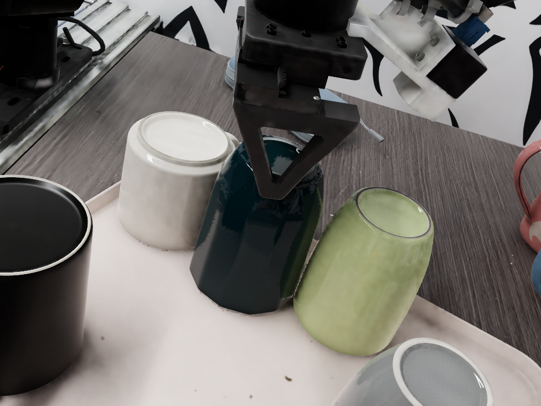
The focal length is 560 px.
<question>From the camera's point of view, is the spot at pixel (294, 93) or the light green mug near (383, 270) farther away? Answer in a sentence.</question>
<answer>Of the light green mug near (383, 270) and the spot at pixel (294, 93), the one sitting further away is the light green mug near (383, 270).</answer>
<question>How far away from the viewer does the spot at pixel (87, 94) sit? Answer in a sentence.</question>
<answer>The spot at pixel (87, 94) lies at roughly 60.3 centimetres from the camera.</answer>
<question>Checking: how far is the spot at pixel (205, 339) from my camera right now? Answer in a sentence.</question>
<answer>In this image, the depth of the spot at pixel (205, 339) is roughly 38.5 centimetres.</answer>
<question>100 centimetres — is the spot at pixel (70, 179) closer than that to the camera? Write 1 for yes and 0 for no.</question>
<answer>1</answer>
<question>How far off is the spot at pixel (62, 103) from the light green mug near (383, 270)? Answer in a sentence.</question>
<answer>In the real scene, the light green mug near (383, 270) and the spot at pixel (62, 103) are separated by 38.8 centimetres, point to point.</answer>
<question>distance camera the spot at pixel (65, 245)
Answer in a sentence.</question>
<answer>The spot at pixel (65, 245) appears at a camera distance of 29.0 centimetres.</answer>
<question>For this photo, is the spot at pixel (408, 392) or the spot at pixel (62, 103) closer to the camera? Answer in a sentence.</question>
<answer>Looking at the spot at pixel (408, 392) and the spot at pixel (62, 103), what sits nearer the lens is the spot at pixel (408, 392).</answer>
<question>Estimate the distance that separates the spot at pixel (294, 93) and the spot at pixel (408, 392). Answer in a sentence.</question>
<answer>The 3D distance between the spot at pixel (294, 93) and the spot at pixel (408, 392) comes to 15.6 centimetres.</answer>
